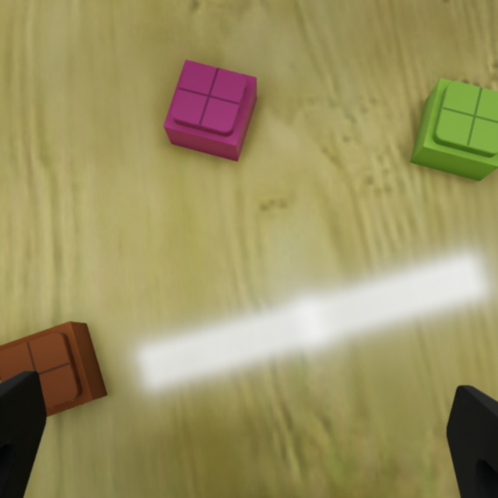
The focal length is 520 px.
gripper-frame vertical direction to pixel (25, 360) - Down
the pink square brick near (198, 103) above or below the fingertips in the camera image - Above
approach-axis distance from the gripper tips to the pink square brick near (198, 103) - 12.9 cm
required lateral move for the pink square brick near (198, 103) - Left
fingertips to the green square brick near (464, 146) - 14.8 cm
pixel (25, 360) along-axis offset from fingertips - 6.7 cm
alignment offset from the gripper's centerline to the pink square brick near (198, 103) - 2.3 cm left, 4.0 cm up
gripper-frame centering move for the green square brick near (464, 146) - 8.4 cm right, 2.5 cm up
